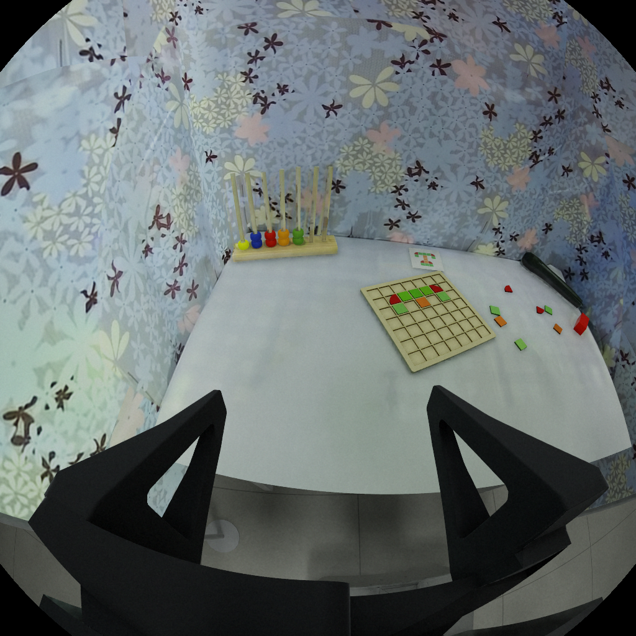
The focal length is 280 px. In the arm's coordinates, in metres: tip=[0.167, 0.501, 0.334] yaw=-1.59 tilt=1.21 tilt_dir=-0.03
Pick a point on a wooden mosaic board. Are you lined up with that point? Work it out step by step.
Wooden mosaic board: at (443, 338)
Spot straight below the gripper: (320, 486)
Gap right in the picture: about 0.231 m
Gap up in the picture: about 0.252 m
Picture right, in the arm's axes = (cos(yaw), sin(yaw)) = (cos(-1.59), sin(-1.59)) = (-0.019, -1.000)
Picture up, in the arm's axes = (-sin(yaw), cos(yaw)) = (1.000, -0.019)
Move = gap right * picture right + gap up * picture up = 0.231 * (-0.019, -1.000) + 0.252 * (1.000, -0.019) = (0.248, -0.236) m
Goal = tip + move = (0.167, 0.501) + (0.248, -0.236) = (0.415, 0.265) m
Distance to move = sqrt(0.248^2 + (-0.236)^2) = 0.342 m
Lined up (within 0.02 m)? 0.342 >= 0.02, so no
